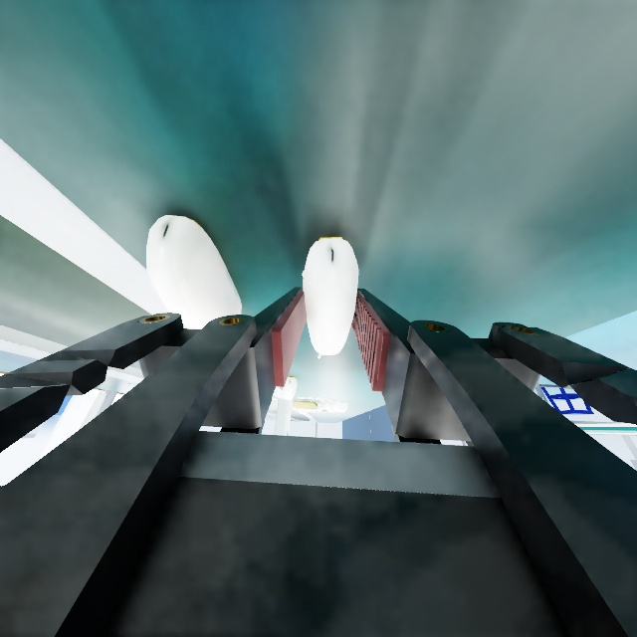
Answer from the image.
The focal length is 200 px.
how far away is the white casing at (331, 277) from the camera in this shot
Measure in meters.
0.090 meters.

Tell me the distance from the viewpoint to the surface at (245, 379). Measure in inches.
1.8 inches.

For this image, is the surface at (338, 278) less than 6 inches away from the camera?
Yes.

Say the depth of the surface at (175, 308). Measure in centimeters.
10.8 centimeters.

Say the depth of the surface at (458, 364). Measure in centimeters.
3.0 centimeters.

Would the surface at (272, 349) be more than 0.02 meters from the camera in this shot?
Yes.

